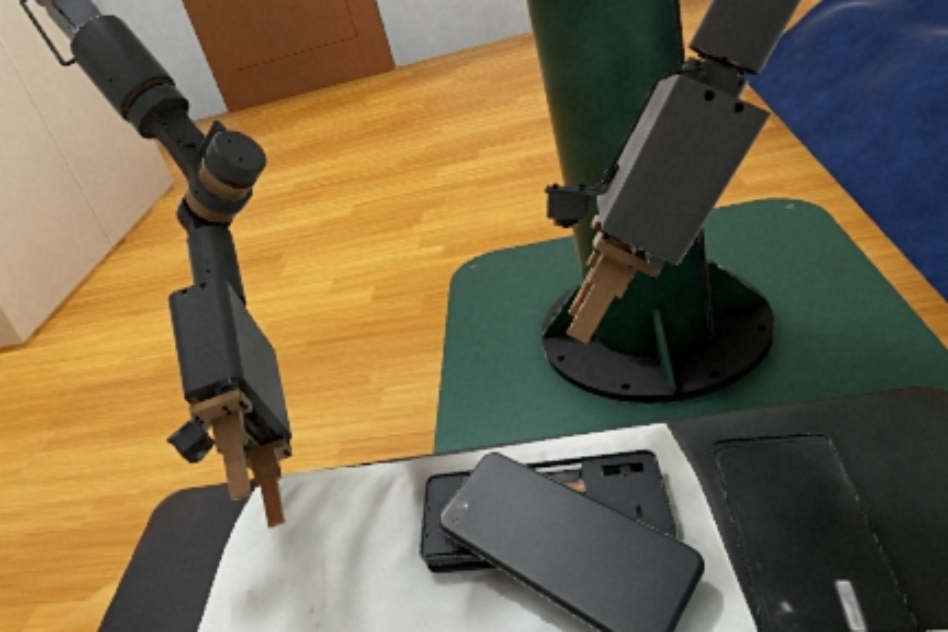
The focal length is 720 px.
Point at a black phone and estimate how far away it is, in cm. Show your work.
Location: (630, 604)
Opposite edges: (454, 496), (684, 610)
Size in the image = √((684 - 454)² + (610 - 496)²) = 257 px
Actual size ≈ 17.1 cm
Distance = focal length × actual size / size in the image = 720 × 17.1 / 257 = 47.9 cm
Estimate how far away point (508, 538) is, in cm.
50.5
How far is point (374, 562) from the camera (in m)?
0.55
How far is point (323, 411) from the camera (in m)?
1.28
